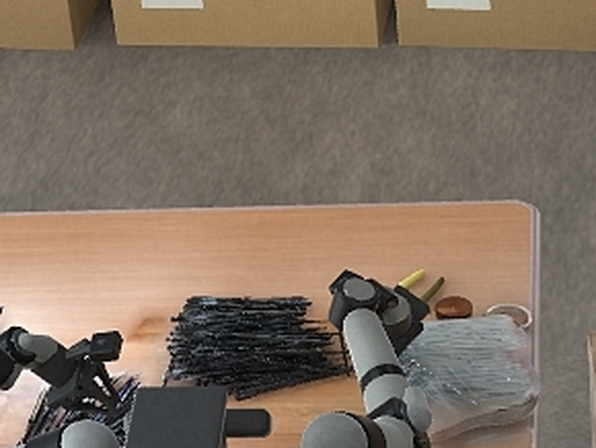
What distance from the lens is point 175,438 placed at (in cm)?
327.7

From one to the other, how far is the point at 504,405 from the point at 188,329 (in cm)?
53.2

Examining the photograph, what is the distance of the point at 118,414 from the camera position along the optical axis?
14.166 ft

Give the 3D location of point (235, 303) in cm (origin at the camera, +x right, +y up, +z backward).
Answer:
(-10.0, -12.6, -453.5)

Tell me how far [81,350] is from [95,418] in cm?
25.7

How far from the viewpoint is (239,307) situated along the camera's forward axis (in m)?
4.516

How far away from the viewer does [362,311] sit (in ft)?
13.077

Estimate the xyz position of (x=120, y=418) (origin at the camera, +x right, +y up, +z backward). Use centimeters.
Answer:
(-26.9, -29.4, -431.3)

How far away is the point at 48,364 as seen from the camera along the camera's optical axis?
4073 mm

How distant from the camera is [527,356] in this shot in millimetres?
4272

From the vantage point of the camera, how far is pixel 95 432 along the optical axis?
3.602 meters

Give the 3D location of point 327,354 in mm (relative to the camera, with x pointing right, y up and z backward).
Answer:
(46, -200, -4378)

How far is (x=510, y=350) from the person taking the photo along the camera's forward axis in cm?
428.0

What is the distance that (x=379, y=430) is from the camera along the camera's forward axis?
11.807ft
